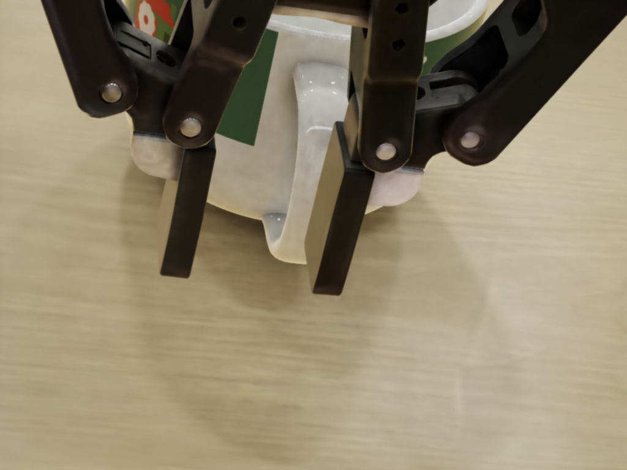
1. The spot at pixel <589, 132> or the spot at pixel <173, 371>, farther from camera? Answer in JSON.
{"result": "spot at pixel <589, 132>"}
2. What's the as-the-crow-flies distance from the spot at pixel <332, 86> to the spot at pixel <173, 371> (cm)? Answer in JSON.
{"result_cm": 9.9}
3. Please report the distance between the lens and the spot at pixel <232, 147>. (in cm) Answer in JSON.
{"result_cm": 60.2}
4. What's the range from the camera to the spot at pixel <332, 86> (cm)? Answer in JSON.
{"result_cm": 57.3}
5. What distance is the spot at pixel <3, 322> from the camera at (cm)? Answer in JSON.
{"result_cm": 57.5}
